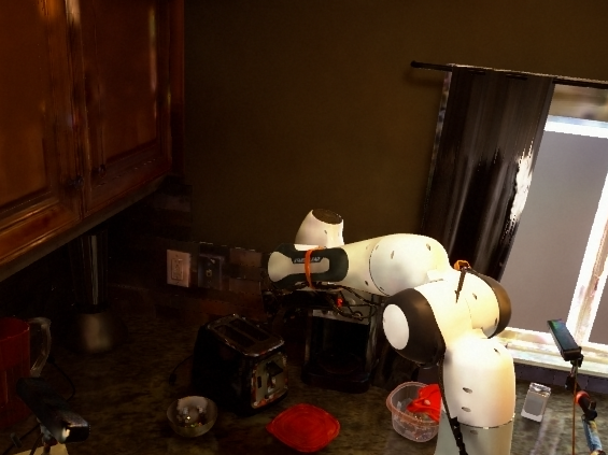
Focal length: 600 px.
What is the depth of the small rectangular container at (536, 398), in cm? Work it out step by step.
Real size ~ 10.2 cm
Edges: (530, 419), (541, 385)
Size in pixels = sqrt((541 - 530)**2 + (419 - 385)**2) = 36 px
Distance from the camera = focal length * real size / size in pixels = 600 * 10.2 / 36 = 170.0 cm
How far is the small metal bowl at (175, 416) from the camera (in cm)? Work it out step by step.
Real size ~ 12.1 cm
Edges: (167, 416), (217, 416)
Size in pixels = 217 - 167 = 50 px
Distance from the camera = focal length * real size / size in pixels = 600 * 12.1 / 50 = 145.2 cm
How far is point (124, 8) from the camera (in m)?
1.358
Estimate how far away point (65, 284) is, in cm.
184.6
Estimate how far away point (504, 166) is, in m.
1.572
